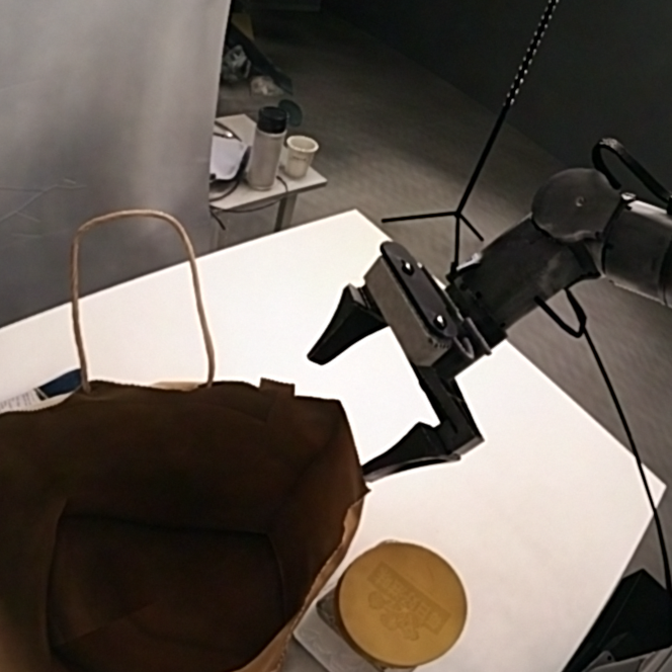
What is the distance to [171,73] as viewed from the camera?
2.326 ft

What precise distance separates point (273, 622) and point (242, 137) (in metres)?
1.173

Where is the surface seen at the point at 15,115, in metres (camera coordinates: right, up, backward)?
(-0.542, 0.343, -0.651)

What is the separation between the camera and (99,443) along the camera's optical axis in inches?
12.77

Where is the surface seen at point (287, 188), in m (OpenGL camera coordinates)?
(-0.116, 0.342, -1.125)

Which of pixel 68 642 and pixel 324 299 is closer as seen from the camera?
pixel 68 642

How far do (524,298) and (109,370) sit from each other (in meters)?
0.458

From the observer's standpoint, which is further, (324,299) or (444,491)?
(324,299)

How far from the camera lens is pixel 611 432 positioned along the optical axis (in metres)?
1.668

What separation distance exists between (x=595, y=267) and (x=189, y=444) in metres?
0.313

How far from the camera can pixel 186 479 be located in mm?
380

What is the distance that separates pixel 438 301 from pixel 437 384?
0.066m

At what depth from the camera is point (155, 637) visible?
0.371 metres

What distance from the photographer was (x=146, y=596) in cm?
39.4

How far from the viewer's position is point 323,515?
0.319 m

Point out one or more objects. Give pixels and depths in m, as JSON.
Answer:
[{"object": "flask", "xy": [272, 127], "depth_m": 0.990}, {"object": "brown paper bag", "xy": [144, 520], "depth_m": 0.434}, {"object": "jar", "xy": [417, 592], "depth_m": 0.308}]

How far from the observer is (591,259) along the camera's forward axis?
303mm

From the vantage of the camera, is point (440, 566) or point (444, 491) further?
point (444, 491)
